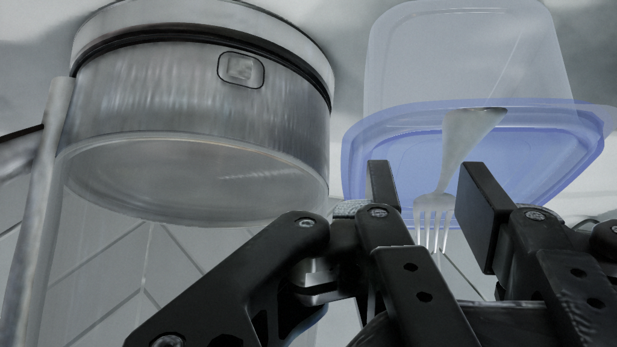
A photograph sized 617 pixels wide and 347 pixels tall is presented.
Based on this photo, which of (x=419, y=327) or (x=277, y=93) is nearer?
(x=419, y=327)

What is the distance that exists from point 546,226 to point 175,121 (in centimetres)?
15.3

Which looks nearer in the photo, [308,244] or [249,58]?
[308,244]

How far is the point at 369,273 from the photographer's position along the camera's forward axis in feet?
0.343

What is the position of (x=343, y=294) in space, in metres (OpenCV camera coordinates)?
(0.009, 0.031, 0.121)

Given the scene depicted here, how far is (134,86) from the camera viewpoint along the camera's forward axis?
0.713 ft

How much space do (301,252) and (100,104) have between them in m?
0.154

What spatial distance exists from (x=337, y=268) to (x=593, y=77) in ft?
0.832

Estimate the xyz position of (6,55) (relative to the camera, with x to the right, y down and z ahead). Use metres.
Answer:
(-0.180, -0.071, 0.283)

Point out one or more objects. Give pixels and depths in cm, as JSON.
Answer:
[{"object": "silver fork", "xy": [457, 146], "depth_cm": 19.7}]

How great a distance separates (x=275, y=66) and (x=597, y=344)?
0.193 m

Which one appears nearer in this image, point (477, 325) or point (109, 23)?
point (477, 325)

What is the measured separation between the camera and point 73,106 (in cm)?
23.6

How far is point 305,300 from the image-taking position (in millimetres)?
119

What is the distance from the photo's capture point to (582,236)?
0.398 ft

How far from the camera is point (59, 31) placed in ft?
0.858

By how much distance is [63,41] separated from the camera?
270 millimetres

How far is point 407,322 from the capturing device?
78mm
